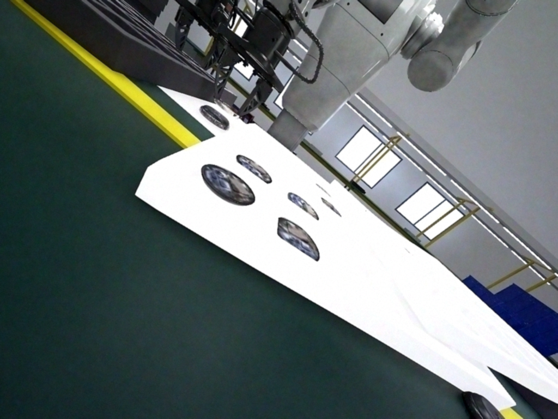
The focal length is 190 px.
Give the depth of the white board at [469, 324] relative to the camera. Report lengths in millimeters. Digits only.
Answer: 218
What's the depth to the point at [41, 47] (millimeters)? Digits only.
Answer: 163
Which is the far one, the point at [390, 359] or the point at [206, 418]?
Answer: point at [390, 359]
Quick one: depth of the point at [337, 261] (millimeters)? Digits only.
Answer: 172
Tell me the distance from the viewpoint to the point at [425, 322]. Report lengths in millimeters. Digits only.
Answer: 191
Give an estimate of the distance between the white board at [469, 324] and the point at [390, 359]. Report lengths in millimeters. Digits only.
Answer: 138
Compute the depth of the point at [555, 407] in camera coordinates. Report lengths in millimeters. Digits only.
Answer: 294
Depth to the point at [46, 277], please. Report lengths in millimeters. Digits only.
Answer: 63
